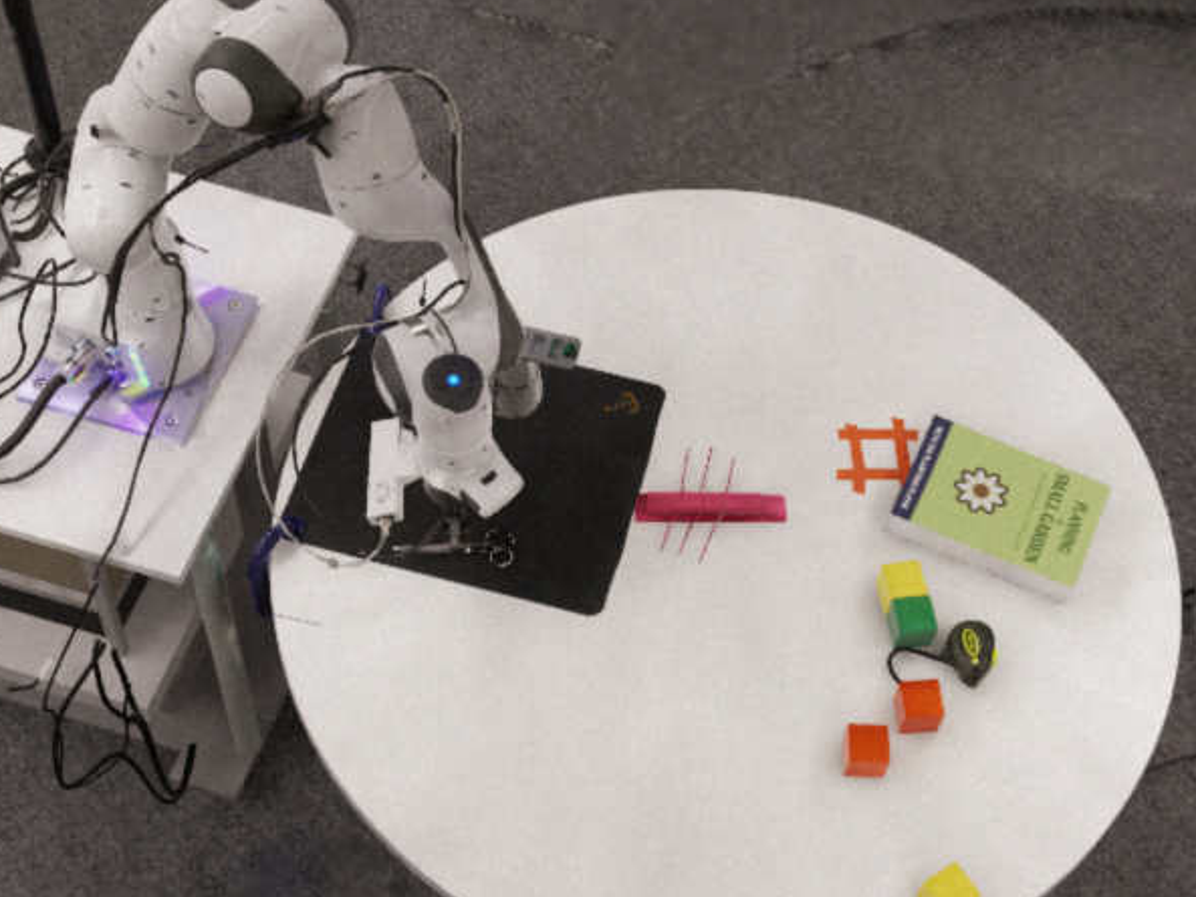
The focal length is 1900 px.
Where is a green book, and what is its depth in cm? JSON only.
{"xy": [961, 519], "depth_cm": 248.7}
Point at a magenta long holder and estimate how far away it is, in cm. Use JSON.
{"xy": [650, 513], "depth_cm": 249.1}
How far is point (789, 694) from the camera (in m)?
2.368
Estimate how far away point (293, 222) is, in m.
2.676
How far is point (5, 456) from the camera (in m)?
2.412
